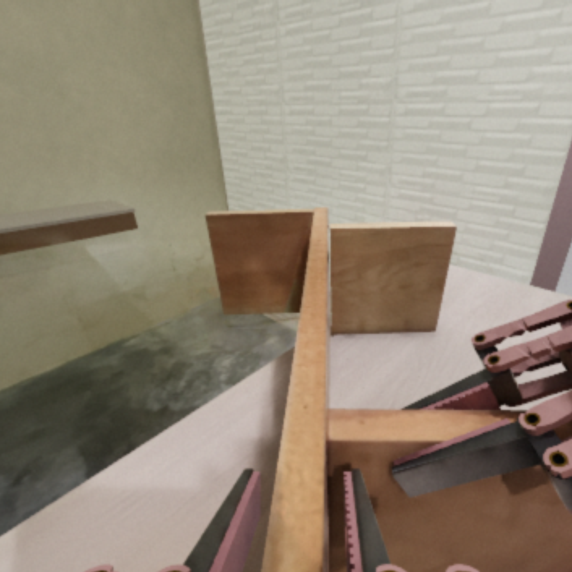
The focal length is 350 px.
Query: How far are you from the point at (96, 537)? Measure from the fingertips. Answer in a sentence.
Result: The gap is 26.0 centimetres.
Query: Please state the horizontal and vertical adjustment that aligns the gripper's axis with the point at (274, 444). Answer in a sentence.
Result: It's 4.7 centimetres left and 7.4 centimetres down.
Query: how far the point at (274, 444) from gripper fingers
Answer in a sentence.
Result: I'd put it at 23.8 centimetres.
